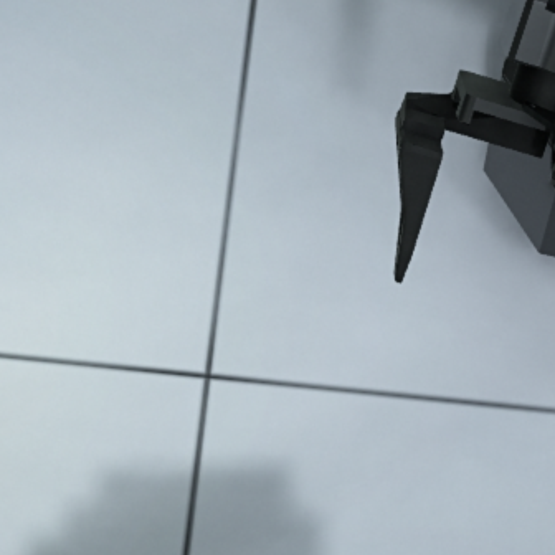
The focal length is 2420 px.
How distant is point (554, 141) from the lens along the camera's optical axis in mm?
1075

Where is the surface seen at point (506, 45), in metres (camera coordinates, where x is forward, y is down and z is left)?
(1.129, -0.108, -0.107)

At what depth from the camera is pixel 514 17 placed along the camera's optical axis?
3.704ft

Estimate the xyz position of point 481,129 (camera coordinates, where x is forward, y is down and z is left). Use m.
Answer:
(1.163, -0.071, -0.098)

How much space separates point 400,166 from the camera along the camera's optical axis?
1124 millimetres

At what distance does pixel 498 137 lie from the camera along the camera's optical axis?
3.818 feet

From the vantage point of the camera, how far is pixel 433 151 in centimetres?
111.7

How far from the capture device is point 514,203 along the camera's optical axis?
2.016 meters

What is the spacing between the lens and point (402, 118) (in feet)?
3.773

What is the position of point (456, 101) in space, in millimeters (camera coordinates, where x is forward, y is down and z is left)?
(1158, -84, -86)

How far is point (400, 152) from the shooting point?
1.119 m

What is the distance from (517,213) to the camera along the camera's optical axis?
6.637 feet
